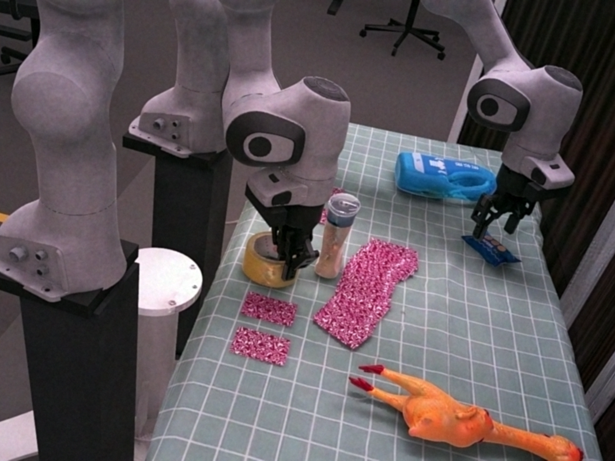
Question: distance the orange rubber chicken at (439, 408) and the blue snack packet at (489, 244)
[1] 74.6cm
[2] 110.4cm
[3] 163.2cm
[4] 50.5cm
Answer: [4] 50.5cm

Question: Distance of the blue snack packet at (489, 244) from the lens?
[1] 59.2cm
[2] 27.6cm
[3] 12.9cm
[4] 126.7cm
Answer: [4] 126.7cm

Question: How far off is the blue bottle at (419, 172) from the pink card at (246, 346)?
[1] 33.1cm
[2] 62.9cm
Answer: [2] 62.9cm

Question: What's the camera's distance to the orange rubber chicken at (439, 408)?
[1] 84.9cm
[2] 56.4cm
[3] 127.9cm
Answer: [1] 84.9cm

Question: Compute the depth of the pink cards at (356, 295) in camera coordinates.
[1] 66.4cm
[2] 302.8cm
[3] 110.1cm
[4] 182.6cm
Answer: [3] 110.1cm

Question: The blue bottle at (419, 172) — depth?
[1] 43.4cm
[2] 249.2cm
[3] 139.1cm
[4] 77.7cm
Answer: [3] 139.1cm

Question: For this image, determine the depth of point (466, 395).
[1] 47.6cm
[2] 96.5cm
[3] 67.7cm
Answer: [2] 96.5cm

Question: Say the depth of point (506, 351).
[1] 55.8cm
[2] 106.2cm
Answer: [2] 106.2cm

